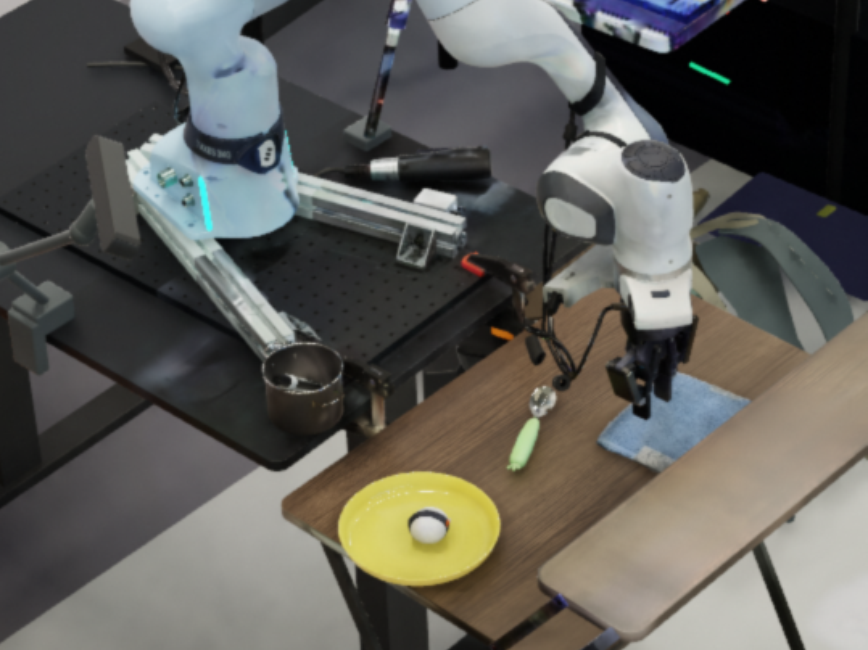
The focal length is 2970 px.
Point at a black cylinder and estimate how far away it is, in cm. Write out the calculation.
Pixel: (462, 156)
Endpoints: (359, 164), (492, 164)
Apparent size = 492 − 359 = 133 px
True size ≈ 17.8 cm
Distance from the camera = focal length × true size / apparent size = 2970 × 17.8 / 133 = 397.5 cm
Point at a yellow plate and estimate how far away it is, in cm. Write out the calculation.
Pixel: (359, 525)
Endpoints: (338, 528), (499, 528)
Apparent size = 499 − 338 = 161 px
True size ≈ 18.3 cm
Distance from the camera = focal length × true size / apparent size = 2970 × 18.3 / 161 = 337.6 cm
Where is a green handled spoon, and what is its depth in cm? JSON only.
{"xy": [524, 449], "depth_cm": 348.4}
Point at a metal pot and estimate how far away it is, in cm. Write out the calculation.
Pixel: (322, 414)
Endpoints: (303, 343), (303, 436)
Apparent size = 436 − 343 = 93 px
True size ≈ 11.4 cm
Distance from the camera = focal length × true size / apparent size = 2970 × 11.4 / 93 = 364.1 cm
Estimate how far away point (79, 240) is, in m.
3.270
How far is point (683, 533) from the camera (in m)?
3.187
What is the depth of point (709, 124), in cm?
514.6
